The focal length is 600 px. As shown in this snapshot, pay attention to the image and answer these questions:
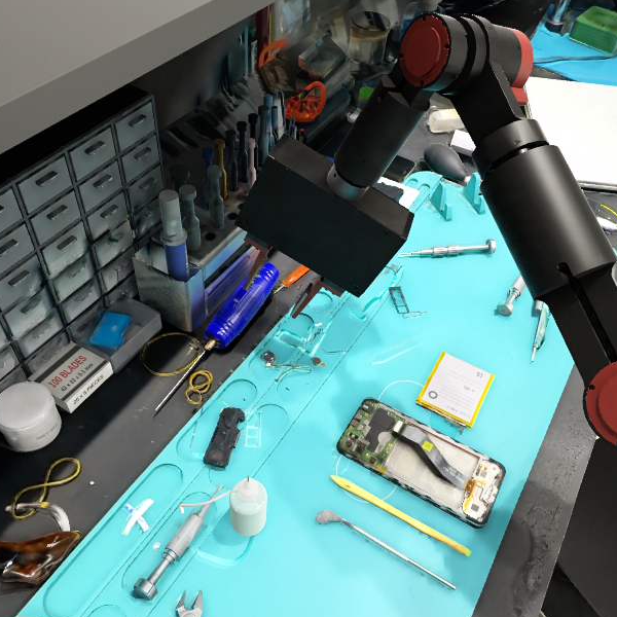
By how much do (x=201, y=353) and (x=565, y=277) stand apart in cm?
40.1

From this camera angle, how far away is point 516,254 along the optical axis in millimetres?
412

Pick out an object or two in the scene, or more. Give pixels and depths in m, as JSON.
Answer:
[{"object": "grey box", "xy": [138, 328], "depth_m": 0.656}, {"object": "battery", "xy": [460, 379], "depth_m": 0.663}, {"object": "black notched block", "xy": [218, 450], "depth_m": 0.583}, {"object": "grey screwdriver", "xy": [141, 584], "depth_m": 0.490}, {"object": "green rectangular block", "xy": [602, 34], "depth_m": 1.166}]

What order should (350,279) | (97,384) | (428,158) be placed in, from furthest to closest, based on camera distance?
(428,158)
(97,384)
(350,279)

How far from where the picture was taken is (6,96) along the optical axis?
231 millimetres

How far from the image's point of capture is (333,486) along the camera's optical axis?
57.6 centimetres

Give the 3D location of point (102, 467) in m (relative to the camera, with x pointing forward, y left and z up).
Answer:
(0.577, 0.196, -0.151)

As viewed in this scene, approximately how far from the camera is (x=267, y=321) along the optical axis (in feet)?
2.33

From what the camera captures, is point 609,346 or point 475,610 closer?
point 609,346

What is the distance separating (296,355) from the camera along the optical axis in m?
0.67

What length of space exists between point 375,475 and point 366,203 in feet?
0.86

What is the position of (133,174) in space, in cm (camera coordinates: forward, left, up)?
(61.4, 17.7, 13.6)

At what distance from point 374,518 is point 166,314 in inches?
12.51

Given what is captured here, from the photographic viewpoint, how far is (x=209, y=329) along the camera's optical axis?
0.66 meters

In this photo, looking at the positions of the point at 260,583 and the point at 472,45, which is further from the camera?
the point at 260,583

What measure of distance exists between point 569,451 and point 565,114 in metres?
0.61

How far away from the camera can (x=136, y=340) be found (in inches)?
25.87

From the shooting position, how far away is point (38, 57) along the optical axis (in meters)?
0.25
